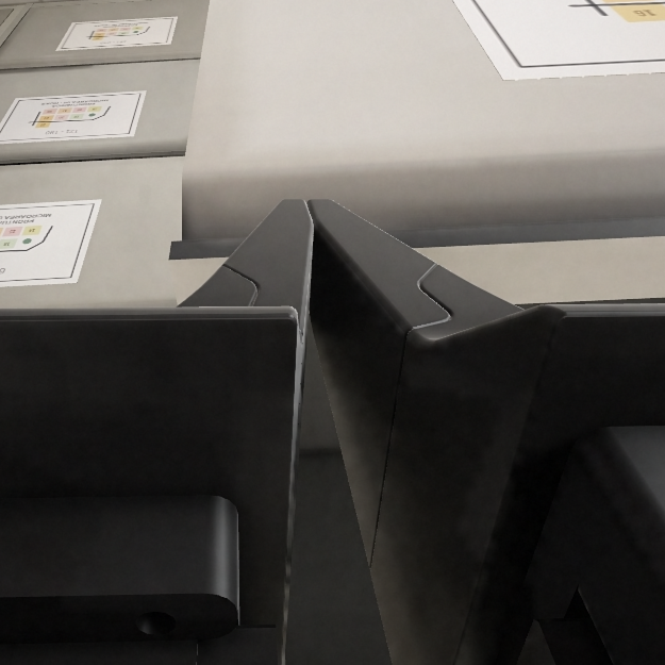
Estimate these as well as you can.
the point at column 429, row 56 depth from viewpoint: 0.227 meters
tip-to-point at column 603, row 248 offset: right 0.073 meters, then down 0.021 meters, then forward 0.028 meters
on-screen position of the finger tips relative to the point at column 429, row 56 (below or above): below
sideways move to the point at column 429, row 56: right 0.056 meters
